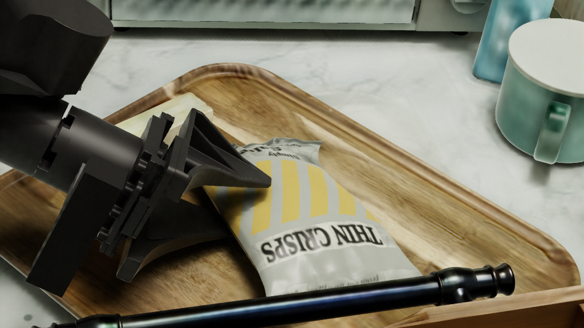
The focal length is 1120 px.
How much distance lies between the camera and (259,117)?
0.970 meters

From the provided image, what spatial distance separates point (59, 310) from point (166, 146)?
140 millimetres

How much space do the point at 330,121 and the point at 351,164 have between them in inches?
2.31

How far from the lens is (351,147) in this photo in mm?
949

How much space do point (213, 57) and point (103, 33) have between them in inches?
13.25

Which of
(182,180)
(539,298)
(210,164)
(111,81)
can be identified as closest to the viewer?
(539,298)

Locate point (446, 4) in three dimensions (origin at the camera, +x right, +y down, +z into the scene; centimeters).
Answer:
(14.8, -15.3, 106.7)

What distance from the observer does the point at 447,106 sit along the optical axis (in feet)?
3.355

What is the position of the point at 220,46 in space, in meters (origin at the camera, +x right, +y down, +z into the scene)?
(-0.068, -0.112, 1.066)

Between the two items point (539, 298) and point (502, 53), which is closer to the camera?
point (539, 298)

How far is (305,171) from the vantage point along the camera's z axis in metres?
0.876

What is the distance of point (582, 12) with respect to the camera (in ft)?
3.657

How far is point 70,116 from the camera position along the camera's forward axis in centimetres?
75.0

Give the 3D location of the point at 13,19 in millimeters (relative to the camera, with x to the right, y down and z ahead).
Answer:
(-173, -90, 693)

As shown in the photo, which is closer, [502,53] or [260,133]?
[260,133]

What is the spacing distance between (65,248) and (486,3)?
54.2 cm

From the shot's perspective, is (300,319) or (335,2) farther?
(335,2)

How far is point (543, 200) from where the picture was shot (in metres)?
0.933

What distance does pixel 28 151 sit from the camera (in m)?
0.738

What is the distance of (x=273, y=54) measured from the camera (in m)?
1.064

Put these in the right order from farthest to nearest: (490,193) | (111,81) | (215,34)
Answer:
1. (215,34)
2. (111,81)
3. (490,193)

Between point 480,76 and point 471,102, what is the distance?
0.038 m

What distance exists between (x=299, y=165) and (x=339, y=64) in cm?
20.5
